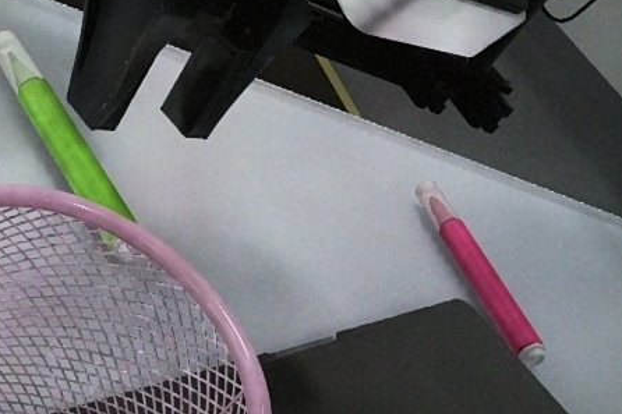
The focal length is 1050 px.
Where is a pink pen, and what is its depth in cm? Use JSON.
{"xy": [520, 332], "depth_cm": 53.5}
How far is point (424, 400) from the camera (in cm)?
43.6
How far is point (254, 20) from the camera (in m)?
0.41
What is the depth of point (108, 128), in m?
0.39
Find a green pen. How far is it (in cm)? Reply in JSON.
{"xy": [56, 134], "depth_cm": 43.5}
